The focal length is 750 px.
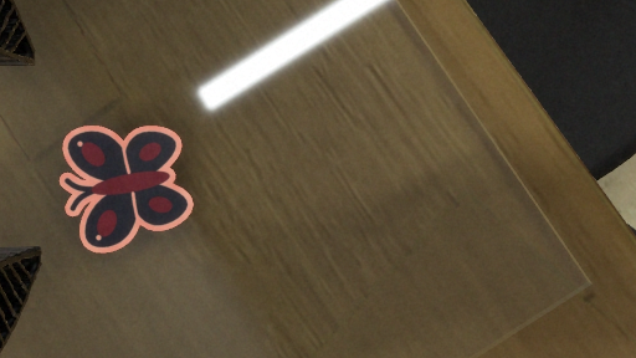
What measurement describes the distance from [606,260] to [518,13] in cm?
54.4

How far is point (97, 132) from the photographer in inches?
8.13

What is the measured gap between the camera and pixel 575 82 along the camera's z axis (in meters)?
0.711

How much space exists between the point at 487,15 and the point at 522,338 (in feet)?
1.802

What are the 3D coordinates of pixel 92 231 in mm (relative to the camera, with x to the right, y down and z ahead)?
(-64, 15, 208)

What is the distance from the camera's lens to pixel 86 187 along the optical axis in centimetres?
20.7

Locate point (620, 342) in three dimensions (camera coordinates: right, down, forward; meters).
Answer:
(0.083, 0.045, 0.209)

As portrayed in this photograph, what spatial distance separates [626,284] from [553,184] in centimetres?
3.3

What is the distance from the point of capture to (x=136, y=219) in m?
0.207

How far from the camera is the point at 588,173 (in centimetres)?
20.7

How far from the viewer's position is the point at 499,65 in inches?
8.16

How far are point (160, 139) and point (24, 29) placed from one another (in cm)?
4.7

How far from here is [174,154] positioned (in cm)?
20.6

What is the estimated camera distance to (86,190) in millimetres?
207

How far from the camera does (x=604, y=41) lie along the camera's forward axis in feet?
2.323

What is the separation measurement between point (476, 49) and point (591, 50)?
550mm

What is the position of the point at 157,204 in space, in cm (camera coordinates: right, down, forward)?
(-4.5, 0.7, 20.7)
